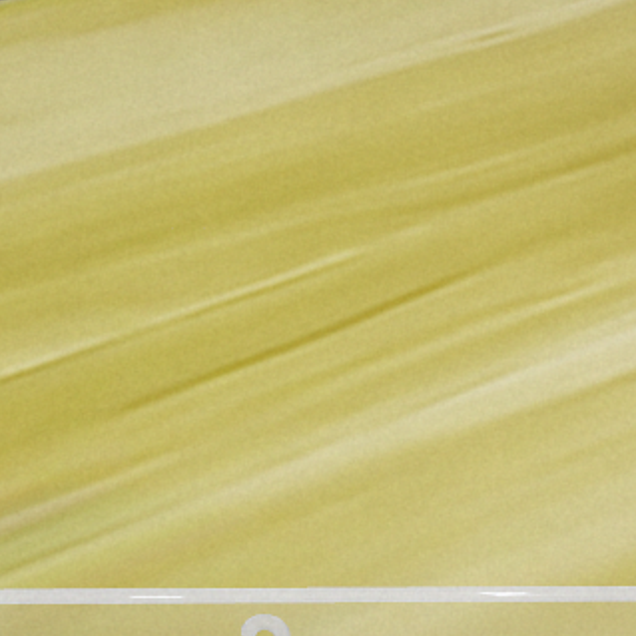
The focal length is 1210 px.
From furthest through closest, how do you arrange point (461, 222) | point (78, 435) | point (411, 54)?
point (411, 54), point (461, 222), point (78, 435)

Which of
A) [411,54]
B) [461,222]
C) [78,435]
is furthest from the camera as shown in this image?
[411,54]

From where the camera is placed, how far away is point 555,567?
0.825ft

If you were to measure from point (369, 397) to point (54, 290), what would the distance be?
91 mm

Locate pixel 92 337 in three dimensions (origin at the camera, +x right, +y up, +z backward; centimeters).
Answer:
(-5.6, -0.5, -30.8)

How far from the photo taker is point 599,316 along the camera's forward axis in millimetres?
306

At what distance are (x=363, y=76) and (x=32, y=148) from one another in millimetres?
104

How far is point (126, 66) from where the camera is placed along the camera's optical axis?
0.397 meters

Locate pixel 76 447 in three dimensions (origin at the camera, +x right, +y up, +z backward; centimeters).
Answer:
(-5.6, -3.0, -28.2)

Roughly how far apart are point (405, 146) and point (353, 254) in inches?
1.97

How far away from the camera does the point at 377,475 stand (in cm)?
27.2

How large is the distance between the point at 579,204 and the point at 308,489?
124mm

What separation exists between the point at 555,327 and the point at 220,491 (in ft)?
0.313

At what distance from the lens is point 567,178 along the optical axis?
0.347 metres

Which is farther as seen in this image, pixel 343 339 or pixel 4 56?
pixel 4 56

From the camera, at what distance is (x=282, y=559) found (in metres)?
0.256

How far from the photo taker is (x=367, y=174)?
352 mm

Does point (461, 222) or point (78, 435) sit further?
point (461, 222)

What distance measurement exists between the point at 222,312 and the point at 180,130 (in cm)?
8.1

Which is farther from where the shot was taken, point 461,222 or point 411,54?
point 411,54

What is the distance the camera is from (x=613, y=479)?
268 millimetres

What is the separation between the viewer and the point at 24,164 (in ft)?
1.185

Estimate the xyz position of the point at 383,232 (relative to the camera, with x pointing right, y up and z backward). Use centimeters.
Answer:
(1.8, 2.3, -33.3)
